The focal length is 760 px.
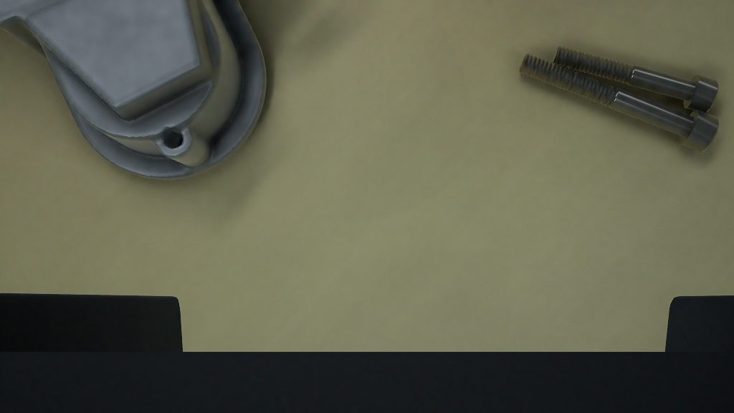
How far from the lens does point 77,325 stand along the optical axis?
0.215 feet

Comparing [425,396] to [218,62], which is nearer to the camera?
[425,396]

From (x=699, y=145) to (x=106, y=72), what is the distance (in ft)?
0.46

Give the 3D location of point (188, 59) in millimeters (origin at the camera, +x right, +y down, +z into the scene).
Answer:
(-37, -31, 160)

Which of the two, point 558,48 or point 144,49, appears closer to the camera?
point 144,49

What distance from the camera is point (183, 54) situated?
6.28 inches

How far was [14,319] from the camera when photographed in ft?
0.18

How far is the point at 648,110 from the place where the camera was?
18.7 centimetres

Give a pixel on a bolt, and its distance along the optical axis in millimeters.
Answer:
(702, 99), 186 millimeters

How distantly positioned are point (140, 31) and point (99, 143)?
4.1cm

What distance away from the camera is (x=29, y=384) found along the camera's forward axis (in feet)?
0.06

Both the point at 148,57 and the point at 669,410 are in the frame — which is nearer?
the point at 669,410

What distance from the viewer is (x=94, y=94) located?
0.17 metres

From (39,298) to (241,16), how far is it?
0.468ft

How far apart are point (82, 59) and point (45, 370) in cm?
15.4

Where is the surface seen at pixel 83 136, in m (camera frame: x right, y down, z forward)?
(-0.071, -0.017, 0.190)

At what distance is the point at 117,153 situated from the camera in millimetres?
189

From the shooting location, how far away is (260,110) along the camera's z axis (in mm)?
191
